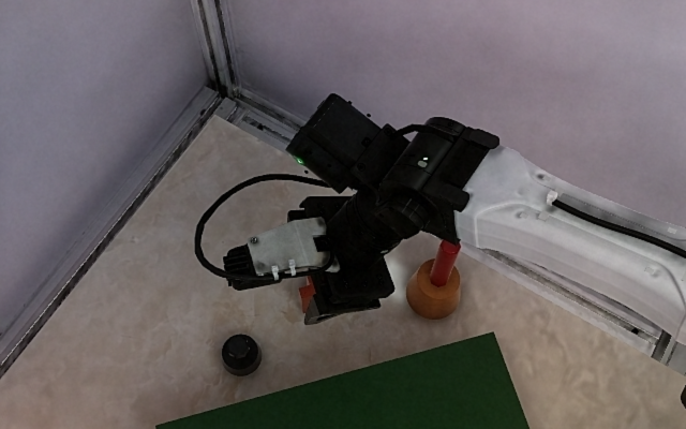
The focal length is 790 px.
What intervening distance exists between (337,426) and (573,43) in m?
0.42

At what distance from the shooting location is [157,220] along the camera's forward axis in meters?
0.96

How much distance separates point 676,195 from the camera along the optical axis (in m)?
0.78

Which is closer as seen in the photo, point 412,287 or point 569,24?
point 569,24

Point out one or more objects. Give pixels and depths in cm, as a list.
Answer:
- weight [238, 354]: 84.8 cm

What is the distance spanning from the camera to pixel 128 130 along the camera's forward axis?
0.95 metres

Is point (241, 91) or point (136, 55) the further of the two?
point (241, 91)

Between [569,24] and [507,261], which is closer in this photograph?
[569,24]

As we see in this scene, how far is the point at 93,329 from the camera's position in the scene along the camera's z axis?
2.966 feet

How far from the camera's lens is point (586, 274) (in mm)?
523

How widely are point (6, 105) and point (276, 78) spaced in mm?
386

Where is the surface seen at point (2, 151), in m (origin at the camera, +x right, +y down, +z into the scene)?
(-0.329, -0.061, 0.762)

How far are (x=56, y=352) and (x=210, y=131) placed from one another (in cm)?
32.9

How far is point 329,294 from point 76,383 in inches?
14.04

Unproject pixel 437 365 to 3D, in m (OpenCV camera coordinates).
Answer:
(0.096, 0.152, 0.799)

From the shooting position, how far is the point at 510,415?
77.9 centimetres

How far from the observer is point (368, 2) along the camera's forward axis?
0.80 metres

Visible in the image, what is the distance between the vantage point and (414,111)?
36.11 inches
